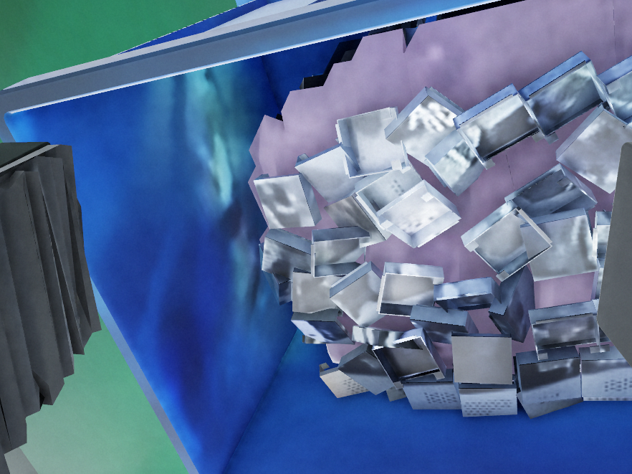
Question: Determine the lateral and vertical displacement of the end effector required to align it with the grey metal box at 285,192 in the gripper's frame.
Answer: The alignment correction needed for the grey metal box at 285,192 in the end effector's frame is 0.039 m to the left and 0.111 m down.

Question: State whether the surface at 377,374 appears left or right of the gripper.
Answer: From what I can see, right.

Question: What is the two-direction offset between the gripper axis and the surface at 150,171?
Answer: Aligning the claw with the surface at 150,171 in the gripper frame takes 0.141 m to the left and 0.096 m down.

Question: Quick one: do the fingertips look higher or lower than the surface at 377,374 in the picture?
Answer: In the picture, the fingertips appear higher than the surface at 377,374.

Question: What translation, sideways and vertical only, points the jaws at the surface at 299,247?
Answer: Jog 0.029 m to the left and 0.156 m down.

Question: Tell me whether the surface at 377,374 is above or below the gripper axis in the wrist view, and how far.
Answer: Target offset 0.265 m down.

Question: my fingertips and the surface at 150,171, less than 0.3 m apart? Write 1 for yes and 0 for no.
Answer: 0

